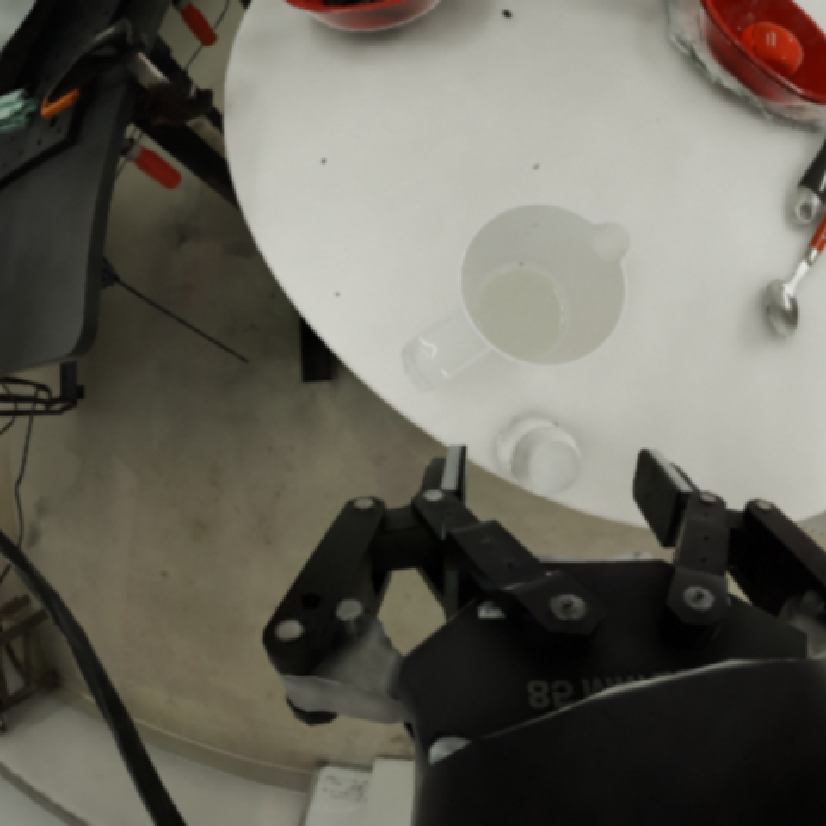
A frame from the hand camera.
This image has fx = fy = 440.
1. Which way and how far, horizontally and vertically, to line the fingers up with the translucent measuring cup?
Left 0.0 inches, then up 2.2 inches.
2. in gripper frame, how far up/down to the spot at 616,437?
Down 1.5 inches.
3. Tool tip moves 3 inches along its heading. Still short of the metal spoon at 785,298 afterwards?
Yes.
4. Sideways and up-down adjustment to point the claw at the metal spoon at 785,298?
Right 8.6 inches, then up 2.6 inches.
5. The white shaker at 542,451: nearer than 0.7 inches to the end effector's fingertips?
No.
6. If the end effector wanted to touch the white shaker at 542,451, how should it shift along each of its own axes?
Right 0.1 inches, then down 0.6 inches, then forward 1.7 inches.
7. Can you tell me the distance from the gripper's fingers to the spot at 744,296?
9.4 inches.
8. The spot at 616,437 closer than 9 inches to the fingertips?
Yes.
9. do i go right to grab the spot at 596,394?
Yes.
